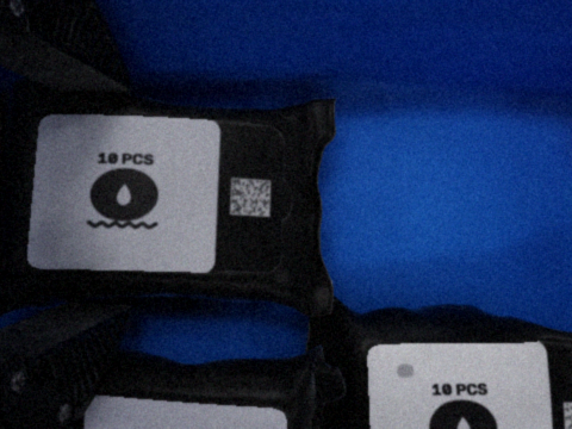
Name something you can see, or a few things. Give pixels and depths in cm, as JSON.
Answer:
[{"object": "black packet", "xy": [53, 235], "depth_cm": 17.1}]

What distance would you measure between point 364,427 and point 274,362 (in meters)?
0.04

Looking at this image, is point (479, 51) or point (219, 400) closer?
point (219, 400)

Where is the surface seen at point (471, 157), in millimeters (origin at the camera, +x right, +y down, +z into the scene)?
(83, -25, 226)

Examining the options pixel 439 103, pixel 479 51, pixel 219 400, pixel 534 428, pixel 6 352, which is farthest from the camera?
pixel 439 103

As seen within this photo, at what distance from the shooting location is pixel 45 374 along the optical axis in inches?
5.09

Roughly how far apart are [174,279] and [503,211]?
146mm

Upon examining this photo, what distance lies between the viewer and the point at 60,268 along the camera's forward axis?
0.557ft

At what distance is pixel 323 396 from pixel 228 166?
87 millimetres

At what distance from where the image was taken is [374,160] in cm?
21.9

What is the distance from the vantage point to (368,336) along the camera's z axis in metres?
0.18

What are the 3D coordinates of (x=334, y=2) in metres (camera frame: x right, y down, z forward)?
(0.017, -0.074, 0.176)

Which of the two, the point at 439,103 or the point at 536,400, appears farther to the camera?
the point at 439,103

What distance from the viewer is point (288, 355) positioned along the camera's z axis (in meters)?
0.20

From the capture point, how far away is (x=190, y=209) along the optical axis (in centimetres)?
17.4

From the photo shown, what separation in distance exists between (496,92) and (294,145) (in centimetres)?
10.5

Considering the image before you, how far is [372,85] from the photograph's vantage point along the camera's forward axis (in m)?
0.22

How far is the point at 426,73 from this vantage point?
21.7 centimetres
